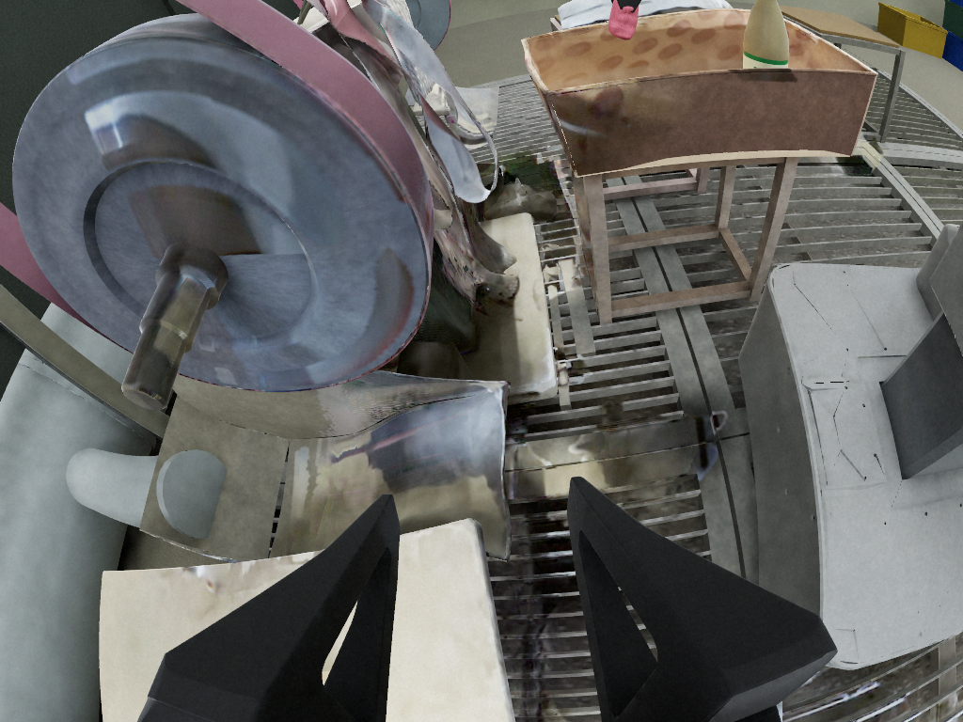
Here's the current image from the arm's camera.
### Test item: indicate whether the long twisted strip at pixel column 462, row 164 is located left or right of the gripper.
left

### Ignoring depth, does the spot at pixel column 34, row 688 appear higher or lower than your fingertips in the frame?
lower

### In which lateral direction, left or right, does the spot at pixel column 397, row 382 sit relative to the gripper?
left

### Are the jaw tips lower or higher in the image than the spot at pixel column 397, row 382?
lower

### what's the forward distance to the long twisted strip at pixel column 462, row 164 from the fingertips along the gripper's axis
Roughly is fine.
about 42 cm

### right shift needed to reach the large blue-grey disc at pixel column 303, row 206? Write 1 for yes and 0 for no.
0

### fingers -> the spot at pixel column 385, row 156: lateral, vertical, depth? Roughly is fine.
4 cm left, 9 cm up, 11 cm forward

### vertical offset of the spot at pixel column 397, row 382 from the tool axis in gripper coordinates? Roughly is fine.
17 cm down

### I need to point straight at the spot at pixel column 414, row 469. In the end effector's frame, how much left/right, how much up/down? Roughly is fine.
8 cm left, 26 cm down

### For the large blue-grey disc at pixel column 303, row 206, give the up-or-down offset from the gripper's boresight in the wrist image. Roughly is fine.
7 cm up

